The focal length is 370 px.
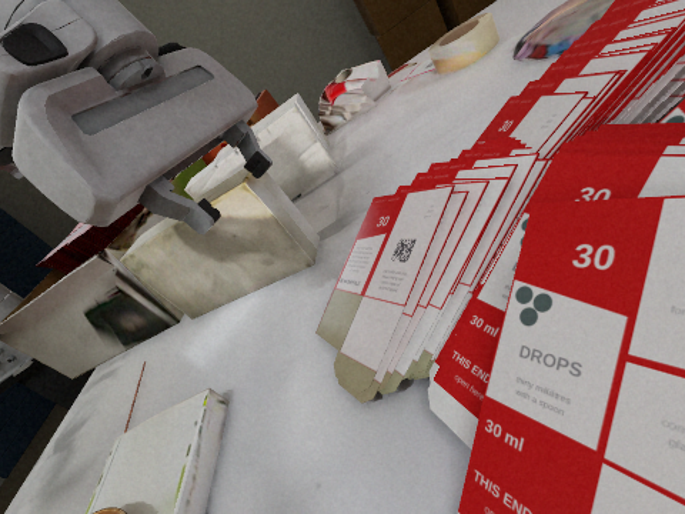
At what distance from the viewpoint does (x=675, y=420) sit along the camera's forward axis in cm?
12.9

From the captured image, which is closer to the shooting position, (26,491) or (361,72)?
(26,491)

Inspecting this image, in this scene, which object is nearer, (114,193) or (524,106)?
(114,193)

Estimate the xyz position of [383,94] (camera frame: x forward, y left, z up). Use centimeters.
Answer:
(86.8, -9.5, 38.2)

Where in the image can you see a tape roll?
[458, 53]

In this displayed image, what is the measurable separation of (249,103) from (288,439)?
293 mm

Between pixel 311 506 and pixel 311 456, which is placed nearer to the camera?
pixel 311 506

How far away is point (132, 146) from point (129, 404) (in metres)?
0.384

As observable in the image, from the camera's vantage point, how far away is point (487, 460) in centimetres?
18.1

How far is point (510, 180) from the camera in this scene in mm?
267

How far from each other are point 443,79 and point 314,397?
2.138ft

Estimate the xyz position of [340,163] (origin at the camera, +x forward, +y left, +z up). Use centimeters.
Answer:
(69.1, 0.5, 17.6)

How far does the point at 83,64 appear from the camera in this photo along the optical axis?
22.6cm

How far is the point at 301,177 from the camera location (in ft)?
2.145

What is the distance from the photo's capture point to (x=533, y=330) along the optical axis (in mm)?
179

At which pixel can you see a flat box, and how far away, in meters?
(424,301), 0.268 meters

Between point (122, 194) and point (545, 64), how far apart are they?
559 mm

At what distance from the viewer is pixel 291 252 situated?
0.454 meters

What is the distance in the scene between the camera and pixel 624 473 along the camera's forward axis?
0.137m
